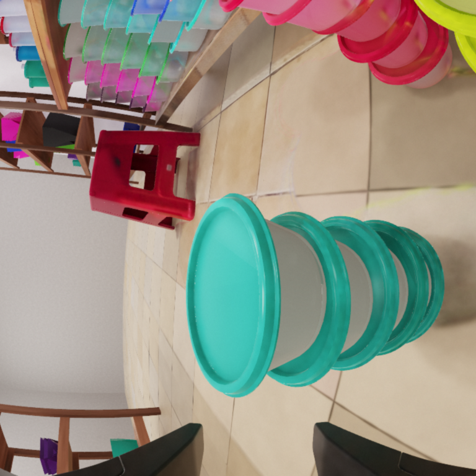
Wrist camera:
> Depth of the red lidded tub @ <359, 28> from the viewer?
25.3 cm
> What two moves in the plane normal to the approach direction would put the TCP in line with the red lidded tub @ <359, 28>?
right 12.2 cm; up 32.5 cm
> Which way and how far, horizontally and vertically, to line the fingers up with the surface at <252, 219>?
left 0.1 cm; up 8.5 cm
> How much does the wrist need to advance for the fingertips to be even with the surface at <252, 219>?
7.6 cm
